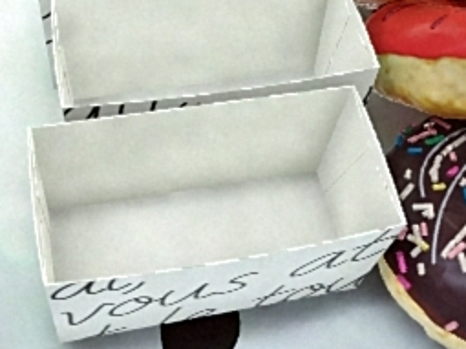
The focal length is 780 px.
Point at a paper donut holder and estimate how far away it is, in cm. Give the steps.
Pixel: (275, 214)
Edge pixels: (36, 236), (389, 171)
Span in the image = √((389 - 36)² + (236 - 171)²) = 359 px
Actual span ≈ 12.3 cm
Depth = focal length × actual span / span in the image = 780 × 12.3 / 359 = 26.7 cm
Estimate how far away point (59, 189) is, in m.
0.273
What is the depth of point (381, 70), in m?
0.282
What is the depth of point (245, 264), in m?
0.227
